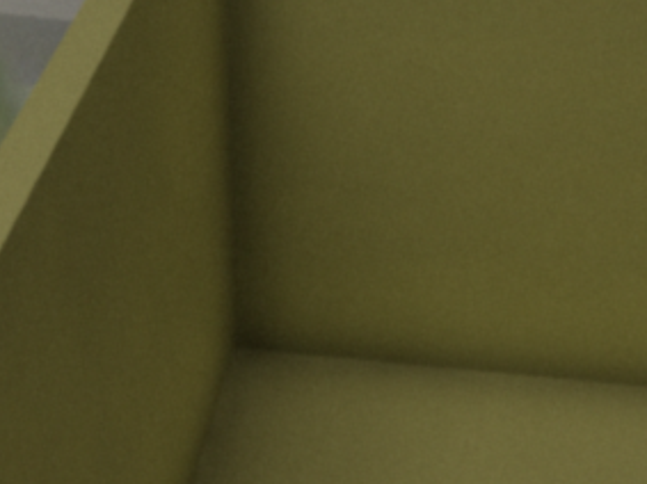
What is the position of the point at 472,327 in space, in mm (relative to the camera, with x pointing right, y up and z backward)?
(19, -11, -216)

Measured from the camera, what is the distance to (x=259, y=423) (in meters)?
0.211

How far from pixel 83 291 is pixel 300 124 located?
64 mm

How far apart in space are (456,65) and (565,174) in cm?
1.9

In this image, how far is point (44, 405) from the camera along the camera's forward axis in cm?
13.4

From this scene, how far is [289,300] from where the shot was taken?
0.712 feet

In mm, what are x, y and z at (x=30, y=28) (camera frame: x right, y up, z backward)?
(-39, 28, -220)

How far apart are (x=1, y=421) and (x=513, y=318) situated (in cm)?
10.3

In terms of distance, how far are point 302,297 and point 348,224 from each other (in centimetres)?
1.3

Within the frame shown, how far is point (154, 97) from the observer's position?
0.161 m

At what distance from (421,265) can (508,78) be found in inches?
1.14

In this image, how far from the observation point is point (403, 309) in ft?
0.707

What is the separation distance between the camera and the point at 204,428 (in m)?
0.206

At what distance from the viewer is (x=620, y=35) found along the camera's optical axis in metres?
0.189

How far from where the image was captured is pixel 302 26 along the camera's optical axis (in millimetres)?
193

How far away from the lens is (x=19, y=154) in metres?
0.128

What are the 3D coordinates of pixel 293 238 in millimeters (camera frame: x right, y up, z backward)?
(-4, 0, -211)
